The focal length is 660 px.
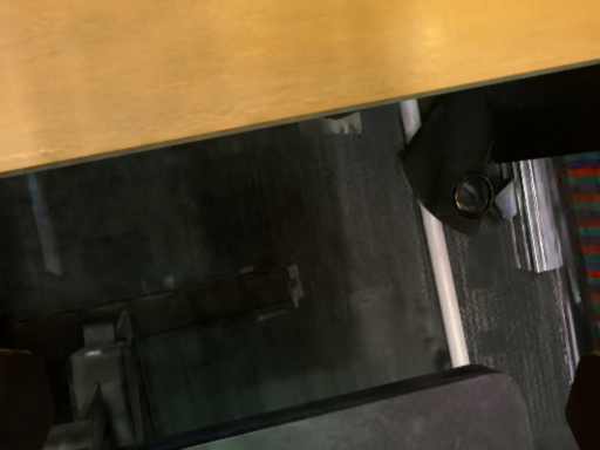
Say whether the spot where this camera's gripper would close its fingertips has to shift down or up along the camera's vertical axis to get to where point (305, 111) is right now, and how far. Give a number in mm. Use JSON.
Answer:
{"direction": "up", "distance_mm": 64}

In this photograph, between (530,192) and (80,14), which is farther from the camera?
(530,192)

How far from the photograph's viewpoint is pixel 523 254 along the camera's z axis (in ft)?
3.79

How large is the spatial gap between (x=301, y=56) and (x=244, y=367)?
931 mm

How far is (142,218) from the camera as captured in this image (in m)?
1.07

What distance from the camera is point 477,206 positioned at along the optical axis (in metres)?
1.10

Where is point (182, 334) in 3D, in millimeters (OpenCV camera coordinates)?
(-197, 183, 1094)

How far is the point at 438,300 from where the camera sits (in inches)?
46.27

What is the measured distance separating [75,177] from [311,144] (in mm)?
389

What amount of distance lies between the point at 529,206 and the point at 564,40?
89.3 cm

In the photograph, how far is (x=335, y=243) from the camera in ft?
3.72

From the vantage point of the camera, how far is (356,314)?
1148 millimetres

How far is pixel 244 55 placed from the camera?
0.24 metres

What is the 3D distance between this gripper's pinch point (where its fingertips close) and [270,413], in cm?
19.5

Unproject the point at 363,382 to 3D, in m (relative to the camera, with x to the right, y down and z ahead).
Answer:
(0.113, 0.278, 1.157)

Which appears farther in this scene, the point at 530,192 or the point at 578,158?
the point at 530,192

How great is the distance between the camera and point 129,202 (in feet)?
3.50

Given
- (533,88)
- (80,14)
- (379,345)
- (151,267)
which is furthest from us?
(379,345)

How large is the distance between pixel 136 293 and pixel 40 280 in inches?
5.95

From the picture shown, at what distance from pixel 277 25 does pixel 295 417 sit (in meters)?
0.15

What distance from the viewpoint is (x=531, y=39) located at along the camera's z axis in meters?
0.26

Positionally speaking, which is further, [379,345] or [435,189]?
[379,345]

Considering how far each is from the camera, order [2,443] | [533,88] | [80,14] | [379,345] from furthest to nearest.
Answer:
[379,345]
[533,88]
[80,14]
[2,443]

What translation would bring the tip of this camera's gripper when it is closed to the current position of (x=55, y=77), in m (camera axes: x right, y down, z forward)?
(-0.086, -0.073, 0.133)

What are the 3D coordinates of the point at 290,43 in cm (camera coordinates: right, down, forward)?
(-0.4, -6.6, 24.0)

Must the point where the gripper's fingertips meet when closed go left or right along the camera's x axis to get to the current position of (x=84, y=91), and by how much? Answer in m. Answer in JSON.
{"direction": "left", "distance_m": 0.076}

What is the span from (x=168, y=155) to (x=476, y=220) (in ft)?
1.72
